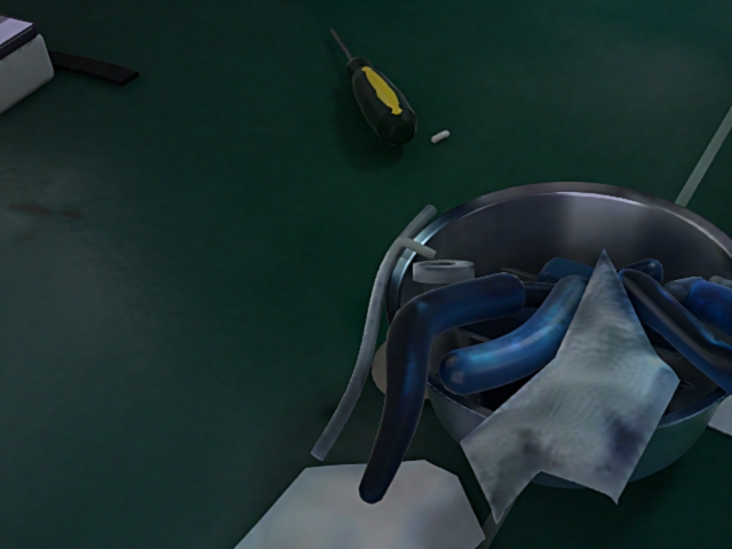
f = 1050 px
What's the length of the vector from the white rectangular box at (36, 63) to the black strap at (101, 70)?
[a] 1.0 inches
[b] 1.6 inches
[b] 1.6 inches
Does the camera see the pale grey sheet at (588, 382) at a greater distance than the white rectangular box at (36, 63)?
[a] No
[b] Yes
[a] No
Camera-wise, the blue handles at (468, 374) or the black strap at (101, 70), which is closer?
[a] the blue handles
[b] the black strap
[a] the blue handles
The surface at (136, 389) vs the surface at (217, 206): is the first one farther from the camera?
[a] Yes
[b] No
[b] No
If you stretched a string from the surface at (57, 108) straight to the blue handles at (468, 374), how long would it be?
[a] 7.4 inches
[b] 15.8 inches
[b] 15.8 inches
